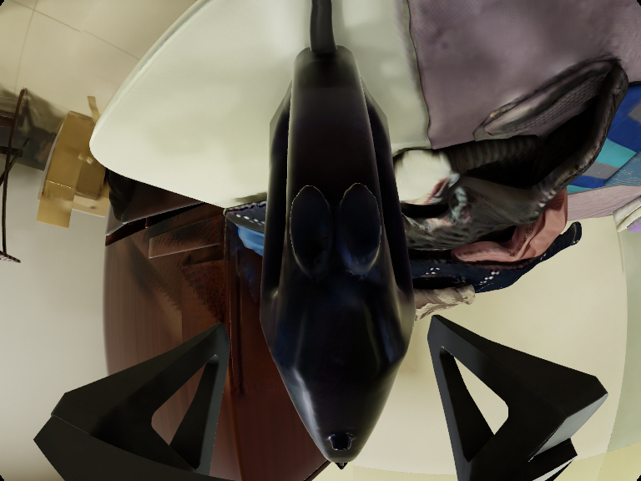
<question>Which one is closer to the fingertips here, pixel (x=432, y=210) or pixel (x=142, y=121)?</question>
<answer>Pixel (x=142, y=121)</answer>
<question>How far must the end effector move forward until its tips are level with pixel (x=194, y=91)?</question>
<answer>Approximately 4 inches</answer>
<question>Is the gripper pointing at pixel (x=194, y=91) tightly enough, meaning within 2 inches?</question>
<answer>No</answer>
